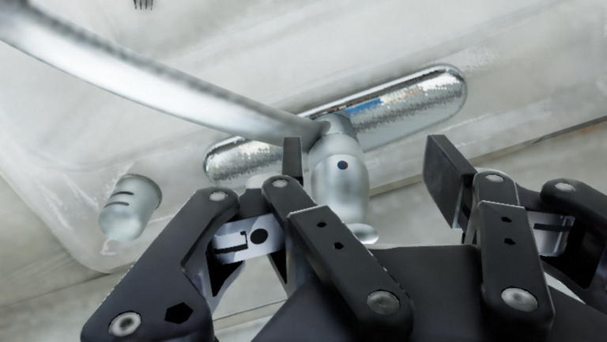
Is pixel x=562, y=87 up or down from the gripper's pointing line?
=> down
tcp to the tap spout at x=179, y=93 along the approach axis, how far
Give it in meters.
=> about 0.071 m
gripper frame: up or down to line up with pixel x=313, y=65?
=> down
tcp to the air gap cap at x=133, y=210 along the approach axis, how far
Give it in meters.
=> about 0.154 m
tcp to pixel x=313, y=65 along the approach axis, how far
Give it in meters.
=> about 0.248 m
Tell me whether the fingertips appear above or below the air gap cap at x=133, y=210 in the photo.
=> above
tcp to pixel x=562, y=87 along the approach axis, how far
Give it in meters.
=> about 0.203 m
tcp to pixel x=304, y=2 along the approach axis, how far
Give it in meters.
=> about 0.384 m
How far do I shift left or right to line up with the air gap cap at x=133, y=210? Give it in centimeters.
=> 17.2 cm left
